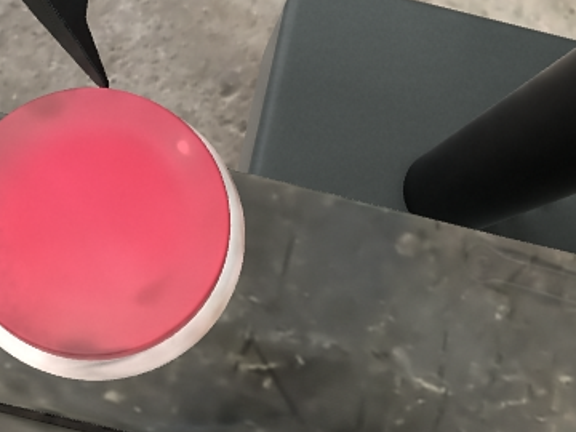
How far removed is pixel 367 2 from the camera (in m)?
1.102

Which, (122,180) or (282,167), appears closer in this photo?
(122,180)

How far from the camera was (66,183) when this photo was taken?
24.1 cm

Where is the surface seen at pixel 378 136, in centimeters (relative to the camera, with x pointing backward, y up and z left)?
(-106.3, 11.3, -12.6)

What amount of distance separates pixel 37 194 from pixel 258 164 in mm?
784

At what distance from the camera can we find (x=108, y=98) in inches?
9.91

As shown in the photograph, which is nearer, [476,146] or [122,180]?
[122,180]

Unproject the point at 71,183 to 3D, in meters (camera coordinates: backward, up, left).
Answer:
(-0.241, 0.012, 0.076)

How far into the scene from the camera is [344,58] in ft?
3.530

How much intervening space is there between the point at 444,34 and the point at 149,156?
94.3cm

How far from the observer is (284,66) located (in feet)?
3.459

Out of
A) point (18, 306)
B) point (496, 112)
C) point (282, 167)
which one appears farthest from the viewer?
point (282, 167)

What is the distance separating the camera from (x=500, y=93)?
3.666ft

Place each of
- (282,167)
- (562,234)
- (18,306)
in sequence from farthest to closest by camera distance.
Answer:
(562,234) → (282,167) → (18,306)

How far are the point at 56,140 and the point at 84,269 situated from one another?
0.156 feet

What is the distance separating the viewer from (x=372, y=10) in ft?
3.612

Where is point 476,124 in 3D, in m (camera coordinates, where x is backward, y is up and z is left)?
(-0.868, 0.105, -0.212)

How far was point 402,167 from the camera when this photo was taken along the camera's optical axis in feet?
3.481

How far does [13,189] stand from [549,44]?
3.484ft

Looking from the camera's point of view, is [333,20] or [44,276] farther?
[333,20]

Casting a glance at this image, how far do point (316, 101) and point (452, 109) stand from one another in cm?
20.2

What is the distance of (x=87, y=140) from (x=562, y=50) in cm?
104.7

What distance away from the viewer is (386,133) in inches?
41.98
